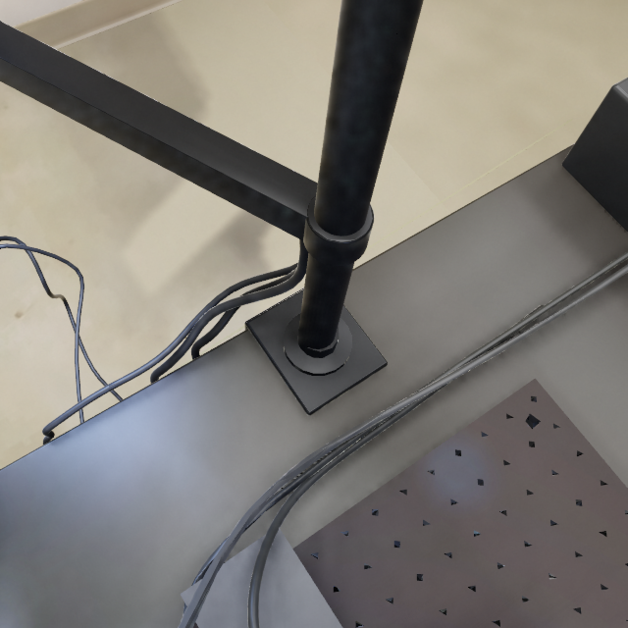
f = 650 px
camera to the surface at (267, 123) distance pls
1658 mm
Measure the surface at (55, 153) to the surface at (190, 334), straight line.
1280 mm
Can you tell if the surface at (350, 20) is more than 500 mm away from the camera? Yes or no?
no
Guess how far the surface at (190, 334) is from the lens.
477 mm
camera to the surface at (372, 441) distance pls
484 mm
How far does the surface at (310, 520) lie from the point of view of this shot?
456 mm
